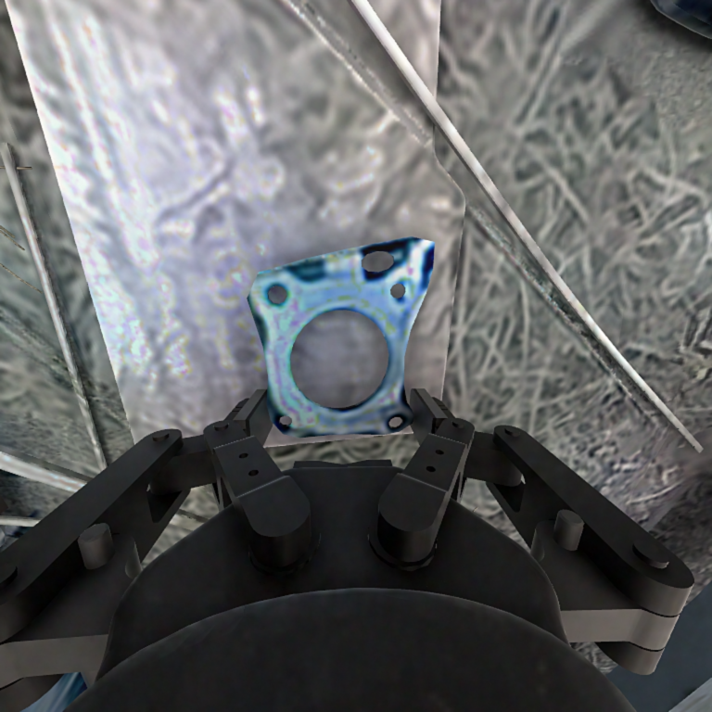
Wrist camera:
Checking: how far is the long pale strip seen at (39,472) from my camera right now in centimetres? A rough figure will do.
Answer:
13
Roughly how far is the long pale strip seen at (39,472) from the metal gasket seen at (346,278) in the actual scene in centimetres? A rough figure will do.
Answer:
18
distance from camera to the metal gasket seen at (346,278) in centimetres? A rough figure will do.
Answer:
12
